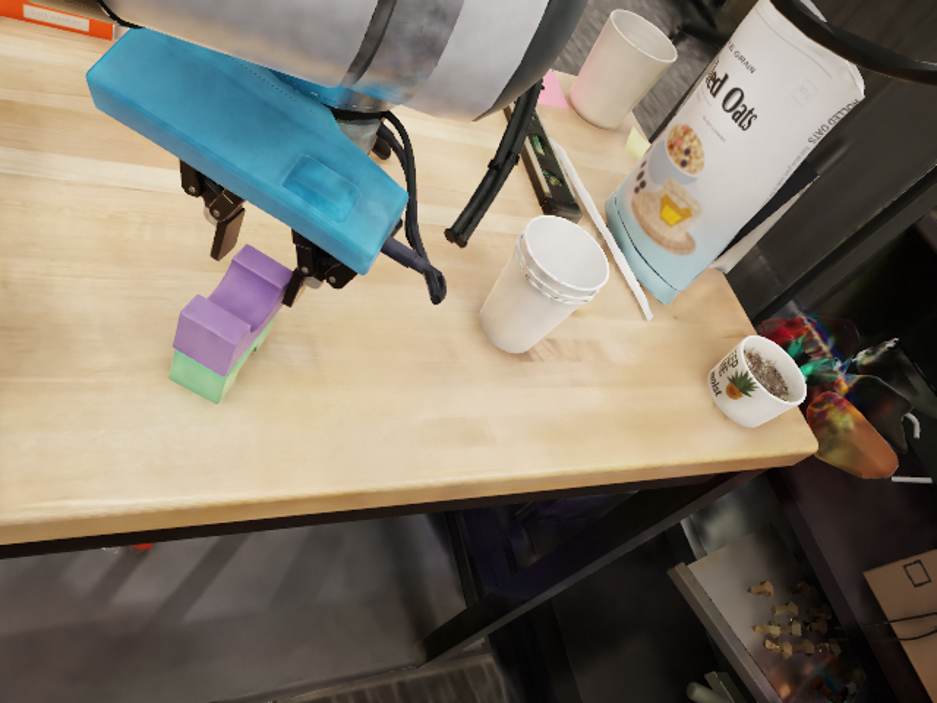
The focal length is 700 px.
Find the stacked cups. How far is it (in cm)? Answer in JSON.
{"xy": [536, 279], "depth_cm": 54.3}
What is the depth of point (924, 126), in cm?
92.1
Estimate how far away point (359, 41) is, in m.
0.20
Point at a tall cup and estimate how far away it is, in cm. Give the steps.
Position in the image: (602, 84)
Edge pixels: (587, 121), (652, 23)
Size in the image = √((652 - 587)² + (121 - 23)²) = 118 px
Physical size ≈ 14.7 cm
Depth = focal length × physical size / size in the image = 700 × 14.7 / 118 = 87.2 cm
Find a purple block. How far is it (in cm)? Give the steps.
Position in the image: (254, 289)
Edge pixels: (190, 358), (272, 259)
Size in the image = √((272 - 190)² + (358 - 259)²) = 129 px
Physical size ≈ 8.3 cm
Depth = focal length × physical size / size in the image = 700 × 8.3 / 129 = 45.0 cm
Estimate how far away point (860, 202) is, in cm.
99.5
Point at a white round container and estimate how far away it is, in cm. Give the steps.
Position in the image: (725, 378)
Edge pixels: (728, 354), (783, 412)
Size in the image = √((783 - 728)² + (412 - 354)²) = 80 px
Physical size ≈ 7.5 cm
Depth = focal length × physical size / size in the image = 700 × 7.5 / 80 = 65.6 cm
